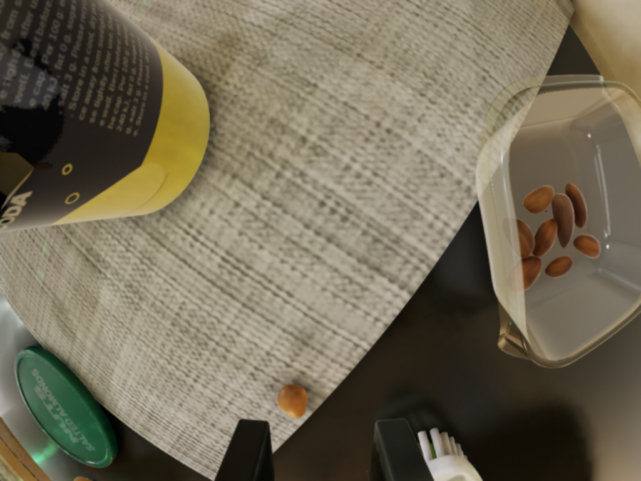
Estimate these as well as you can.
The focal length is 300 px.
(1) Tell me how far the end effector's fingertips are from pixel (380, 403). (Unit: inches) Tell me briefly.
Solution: Distance from the fingertips to pixel (380, 403): 2.1 inches.
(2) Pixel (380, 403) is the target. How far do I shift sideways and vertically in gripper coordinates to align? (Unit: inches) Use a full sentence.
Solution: The alignment correction needed for pixel (380, 403) in gripper coordinates is 0.9 inches right and 0.6 inches down.
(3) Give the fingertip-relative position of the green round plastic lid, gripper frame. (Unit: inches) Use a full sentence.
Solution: To bring the fingertips to the green round plastic lid, the gripper must move 5.5 inches left, 2.5 inches down and 1.9 inches forward.
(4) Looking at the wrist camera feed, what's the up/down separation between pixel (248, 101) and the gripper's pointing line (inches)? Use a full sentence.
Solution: In the end effector frame, the vertical misalignment between the approach axis and pixel (248, 101) is 3.9 inches up.
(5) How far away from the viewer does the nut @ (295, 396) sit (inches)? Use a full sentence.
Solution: The nut @ (295, 396) lies at roughly 4.0 inches from the camera.
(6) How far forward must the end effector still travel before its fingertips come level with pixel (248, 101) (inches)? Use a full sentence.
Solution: The along-axis distance from the fingertips to pixel (248, 101) works out to 1.4 inches.
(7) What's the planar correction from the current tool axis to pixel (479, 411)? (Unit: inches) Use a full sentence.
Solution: To line the gripper up with pixel (479, 411) in its own frame, it should move 2.8 inches right and 1.1 inches down.
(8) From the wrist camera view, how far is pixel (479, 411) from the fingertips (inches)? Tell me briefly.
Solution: Distance from the fingertips to pixel (479, 411): 3.5 inches.
